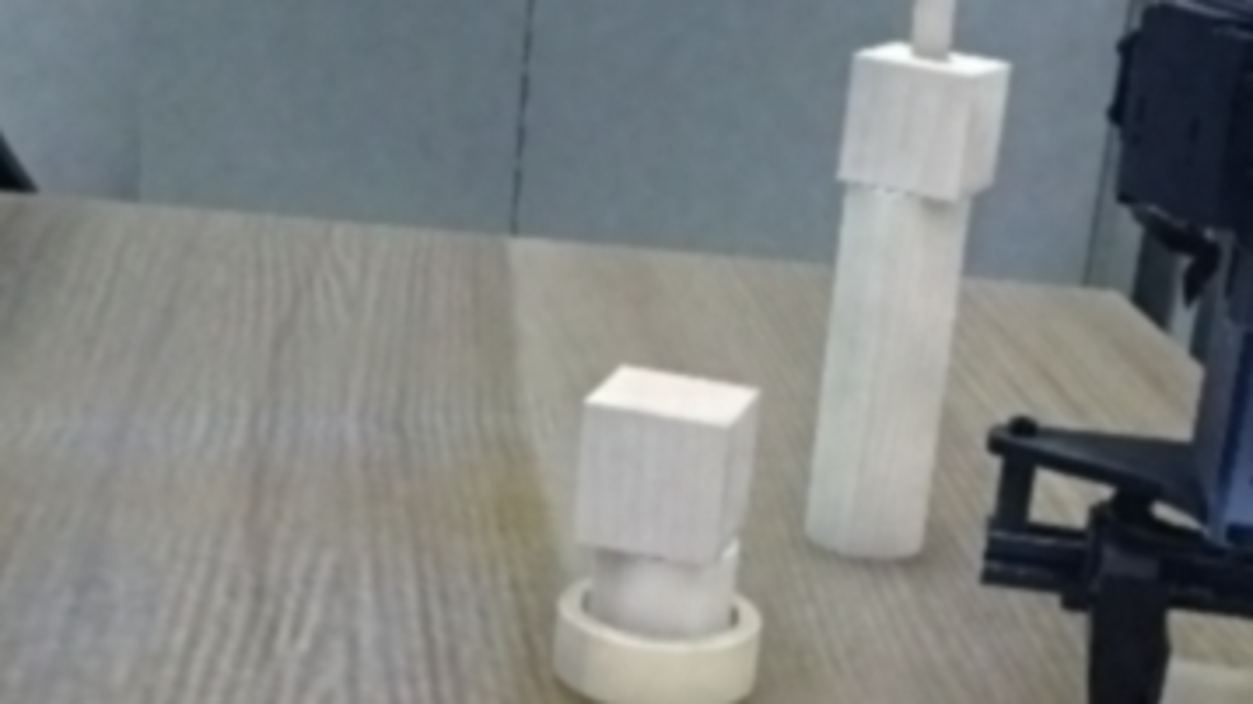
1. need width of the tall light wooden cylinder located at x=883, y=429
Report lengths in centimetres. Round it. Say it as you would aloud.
Three centimetres.
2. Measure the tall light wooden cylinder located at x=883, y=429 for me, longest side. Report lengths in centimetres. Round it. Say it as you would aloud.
Nine centimetres.
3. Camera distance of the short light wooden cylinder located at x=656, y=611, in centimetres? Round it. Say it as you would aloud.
Forty-seven centimetres.
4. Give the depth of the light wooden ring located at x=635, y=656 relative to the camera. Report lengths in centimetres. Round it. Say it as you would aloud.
Forty-seven centimetres.
